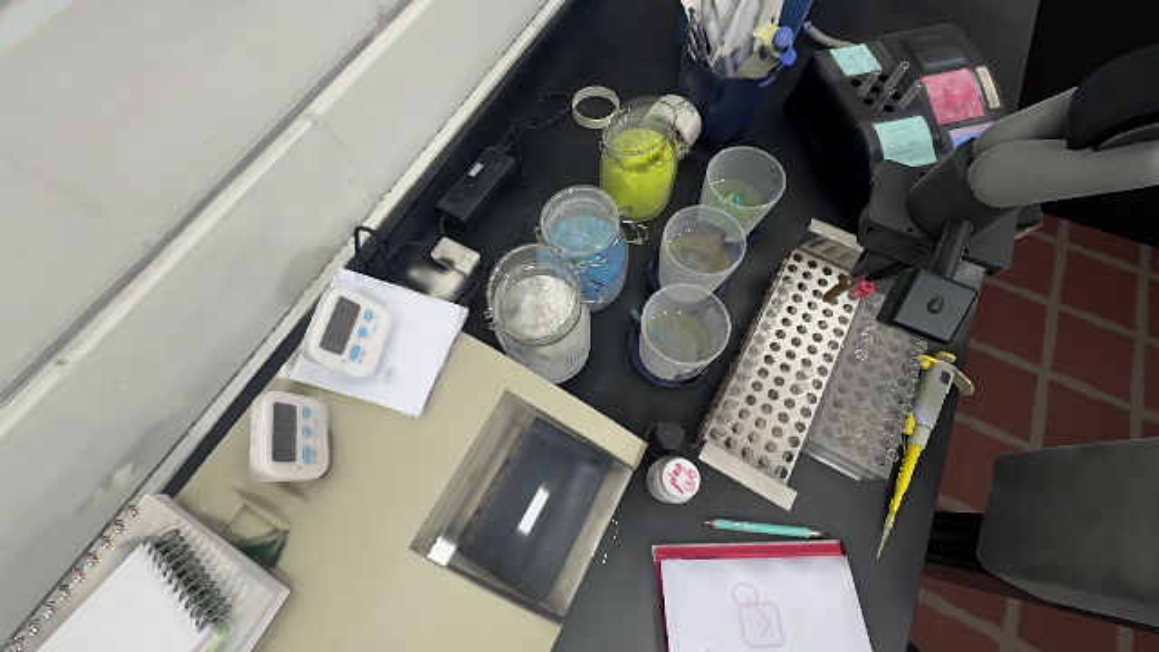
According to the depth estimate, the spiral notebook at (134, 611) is 28.1 centimeters from the camera.
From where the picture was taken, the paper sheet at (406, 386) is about 36.6 centimeters away.
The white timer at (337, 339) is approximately 6.0 centimeters in width.
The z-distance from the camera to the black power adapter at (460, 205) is 62.8 centimeters.
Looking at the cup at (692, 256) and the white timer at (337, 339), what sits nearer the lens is the white timer.
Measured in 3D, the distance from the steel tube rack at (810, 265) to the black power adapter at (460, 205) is 49.7 centimeters.
